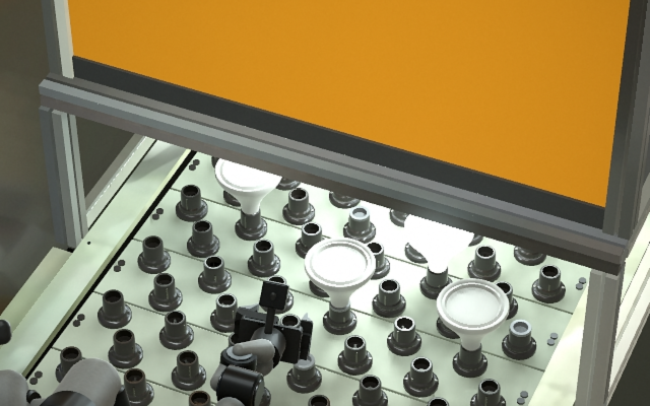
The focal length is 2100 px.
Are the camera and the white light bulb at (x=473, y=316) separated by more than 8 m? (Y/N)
N

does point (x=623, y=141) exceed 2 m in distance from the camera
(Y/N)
Y

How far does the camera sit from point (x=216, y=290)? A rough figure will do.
3.7 m from the camera.

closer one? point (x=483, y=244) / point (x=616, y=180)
Point (x=616, y=180).

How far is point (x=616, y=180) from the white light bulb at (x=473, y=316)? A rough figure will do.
approx 0.4 m

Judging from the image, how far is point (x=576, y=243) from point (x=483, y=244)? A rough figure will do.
Estimated: 0.5 m.

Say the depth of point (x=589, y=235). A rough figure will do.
Point (x=589, y=235) sits about 3.3 m away.

